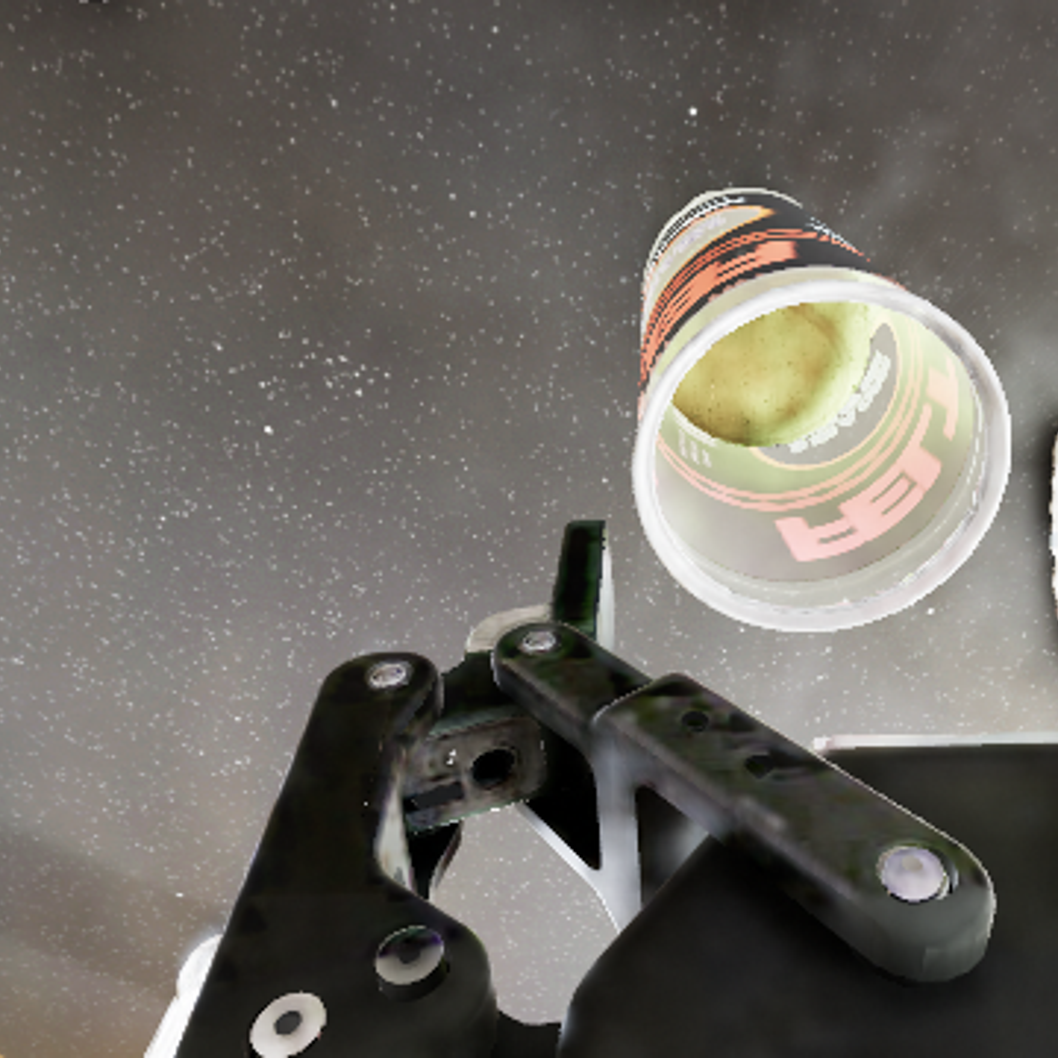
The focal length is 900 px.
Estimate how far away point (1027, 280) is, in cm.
37.6
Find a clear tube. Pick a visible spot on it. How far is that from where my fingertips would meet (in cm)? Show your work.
Where the fingertips would meet: at (835, 537), depth: about 17.3 cm
Clear tube: at (762, 542), depth: about 23.6 cm
Forward = object depth - fingertip depth = 23.6 - 17.3 = 6.3 cm
Right of the fingertips: about -0.7 cm
Down from the fingertips: about 0.2 cm
Straight-line distance = sqrt(forward^2 + right^2 + down^2) = sqrt(6.3^2 + (-0.7)^2 + 0.2^2) = 6.3 cm
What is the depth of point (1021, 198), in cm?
36.2
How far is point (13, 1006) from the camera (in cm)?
57.4
